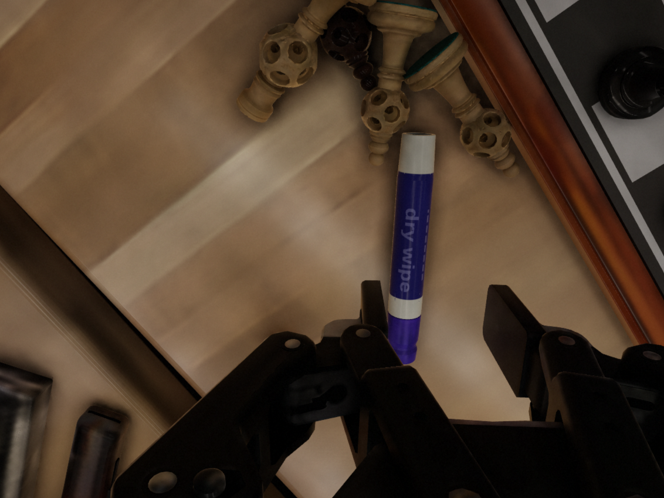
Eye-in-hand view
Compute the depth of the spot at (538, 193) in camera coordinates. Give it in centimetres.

22.2 centimetres

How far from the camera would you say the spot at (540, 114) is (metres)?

0.194 metres

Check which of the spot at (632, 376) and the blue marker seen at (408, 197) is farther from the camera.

The blue marker seen at (408, 197)

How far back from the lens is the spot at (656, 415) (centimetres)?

11.1 centimetres

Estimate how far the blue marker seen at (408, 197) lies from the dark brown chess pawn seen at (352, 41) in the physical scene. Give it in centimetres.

7.1 centimetres

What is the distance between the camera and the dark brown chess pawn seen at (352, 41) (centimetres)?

18.4 centimetres

